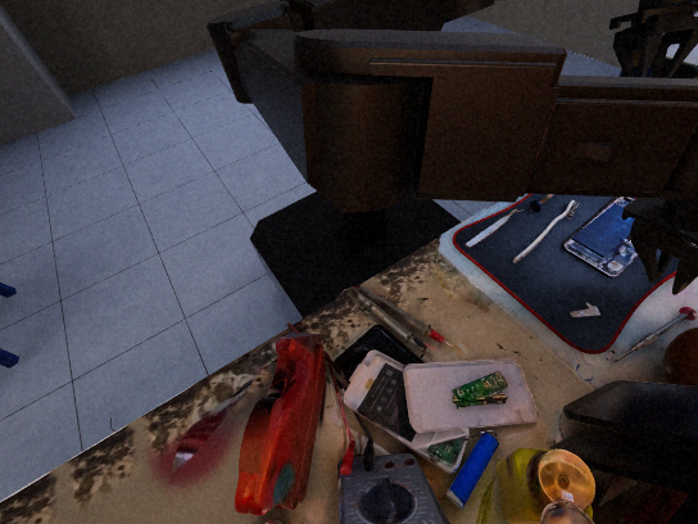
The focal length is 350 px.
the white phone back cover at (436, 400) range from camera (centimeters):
36.8
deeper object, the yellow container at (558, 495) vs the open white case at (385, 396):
open white case
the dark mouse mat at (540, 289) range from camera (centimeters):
45.0
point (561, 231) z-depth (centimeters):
50.3
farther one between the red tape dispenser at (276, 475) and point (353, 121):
red tape dispenser at (276, 475)
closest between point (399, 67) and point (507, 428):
point (399, 67)
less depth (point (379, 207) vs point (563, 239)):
point (379, 207)
